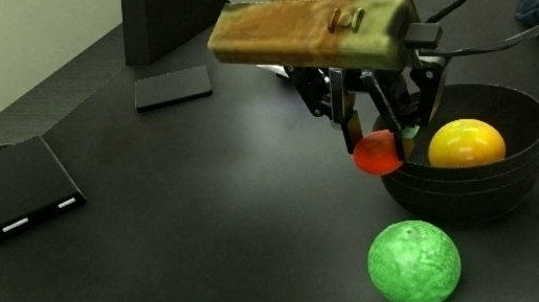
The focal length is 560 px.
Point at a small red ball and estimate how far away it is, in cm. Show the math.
Location: (371, 160)
Endpoints: (369, 133), (383, 174)
Apparent span = √((383 − 369)² + (174 − 133)²) = 43 px
Physical span ≈ 3.9 cm
Distance = focal length × physical span / apparent span = 560 × 3.9 / 43 = 50.8 cm
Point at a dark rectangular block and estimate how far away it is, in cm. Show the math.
Location: (161, 96)
Endpoints: (135, 98), (209, 79)
Apparent span = √((209 − 135)² + (98 − 79)²) = 76 px
Physical span ≈ 14.3 cm
Distance = focal length × physical span / apparent span = 560 × 14.3 / 76 = 105.4 cm
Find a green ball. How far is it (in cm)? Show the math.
Location: (426, 252)
Endpoints: (370, 275), (458, 253)
Apparent span = √((458 − 370)² + (275 − 253)²) = 91 px
Physical span ≈ 7.9 cm
Distance = focal length × physical span / apparent span = 560 × 7.9 / 91 = 48.6 cm
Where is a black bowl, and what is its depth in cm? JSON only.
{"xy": [471, 213], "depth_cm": 55.2}
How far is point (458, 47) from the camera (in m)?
0.93
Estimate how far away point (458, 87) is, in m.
0.64
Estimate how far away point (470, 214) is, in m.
0.55
